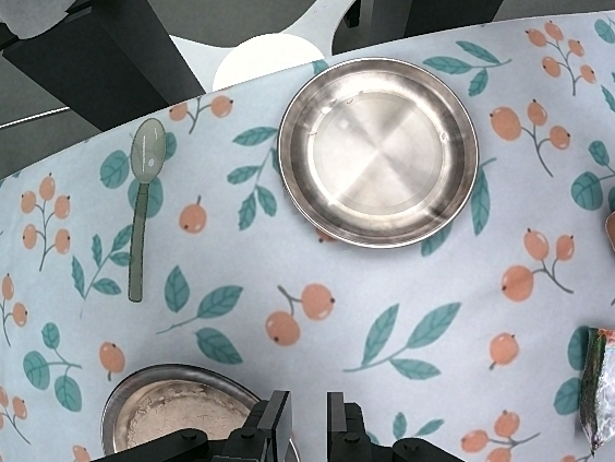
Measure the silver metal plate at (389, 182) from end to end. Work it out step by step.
Physical size ≈ 13.9 cm
Edge pixels: (277, 152), (479, 152)
Size in pixels = 479 − 277 = 202 px
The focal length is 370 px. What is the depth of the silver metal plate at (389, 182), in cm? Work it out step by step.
Distance from the camera = focal length × physical size / size in pixels = 370 × 13.9 / 202 = 25.5 cm
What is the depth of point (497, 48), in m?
0.28
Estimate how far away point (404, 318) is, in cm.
23.1
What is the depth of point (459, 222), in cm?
24.6
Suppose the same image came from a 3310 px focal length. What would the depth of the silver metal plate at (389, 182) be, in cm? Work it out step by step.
Distance from the camera = focal length × physical size / size in pixels = 3310 × 13.9 / 202 = 227.8 cm
